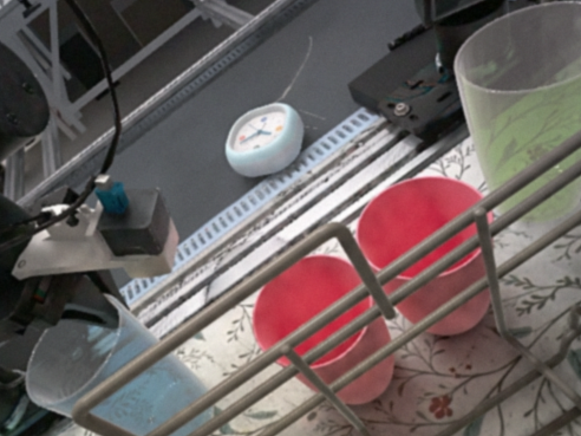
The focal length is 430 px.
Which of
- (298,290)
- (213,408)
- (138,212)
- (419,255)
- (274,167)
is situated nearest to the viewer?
(419,255)

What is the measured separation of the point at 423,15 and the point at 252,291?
13.89 inches

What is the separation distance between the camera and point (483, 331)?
12.89 inches

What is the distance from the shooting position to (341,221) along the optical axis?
444 mm

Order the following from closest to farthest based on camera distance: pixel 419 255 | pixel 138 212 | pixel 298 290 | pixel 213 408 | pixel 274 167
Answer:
1. pixel 419 255
2. pixel 138 212
3. pixel 298 290
4. pixel 213 408
5. pixel 274 167

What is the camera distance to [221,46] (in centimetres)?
84.1

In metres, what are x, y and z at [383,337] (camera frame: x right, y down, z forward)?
(0.057, 0.076, 0.278)

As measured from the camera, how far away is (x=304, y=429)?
0.328 meters

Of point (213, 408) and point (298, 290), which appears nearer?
point (298, 290)

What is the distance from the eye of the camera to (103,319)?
0.303 m

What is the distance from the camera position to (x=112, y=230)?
0.711 feet

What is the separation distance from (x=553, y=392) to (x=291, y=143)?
0.336 m

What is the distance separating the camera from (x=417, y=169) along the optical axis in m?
0.455

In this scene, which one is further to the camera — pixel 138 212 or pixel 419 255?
pixel 138 212

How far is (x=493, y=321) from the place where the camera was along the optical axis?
32.9 centimetres

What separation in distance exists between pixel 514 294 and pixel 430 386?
0.092 m

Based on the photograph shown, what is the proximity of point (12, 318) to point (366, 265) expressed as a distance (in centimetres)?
19.1

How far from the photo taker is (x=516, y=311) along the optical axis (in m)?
0.328

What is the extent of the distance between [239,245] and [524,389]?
287 mm

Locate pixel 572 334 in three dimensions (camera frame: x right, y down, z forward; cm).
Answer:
(15.3, 6.5, 25.7)

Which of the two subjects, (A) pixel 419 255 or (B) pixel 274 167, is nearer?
(A) pixel 419 255

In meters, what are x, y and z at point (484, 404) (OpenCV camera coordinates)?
(0.112, 0.111, 0.267)

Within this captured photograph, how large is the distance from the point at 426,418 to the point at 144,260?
22.0 cm
